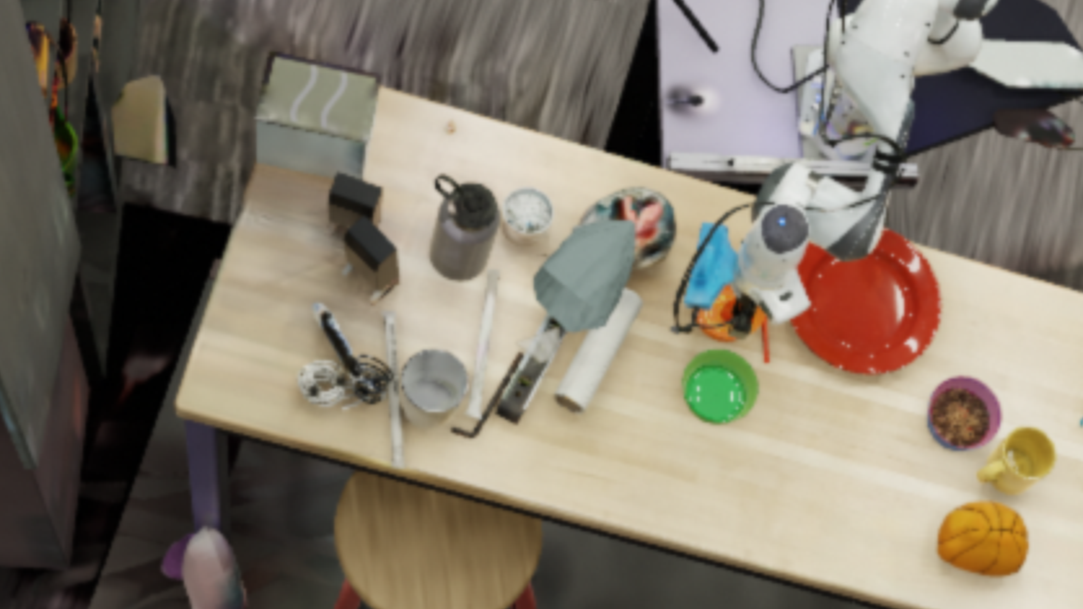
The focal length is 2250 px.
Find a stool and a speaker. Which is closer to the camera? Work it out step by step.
Stool: pixel (410, 527), depth ~ 364.7 cm
Speaker: pixel (348, 195), depth ~ 328.6 cm
Comparison: 328.6 < 364.7
Closer: speaker
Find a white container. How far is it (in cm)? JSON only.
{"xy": [519, 211], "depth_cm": 347.8}
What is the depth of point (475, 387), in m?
3.40
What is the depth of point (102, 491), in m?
4.22
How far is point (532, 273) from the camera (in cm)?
349.4
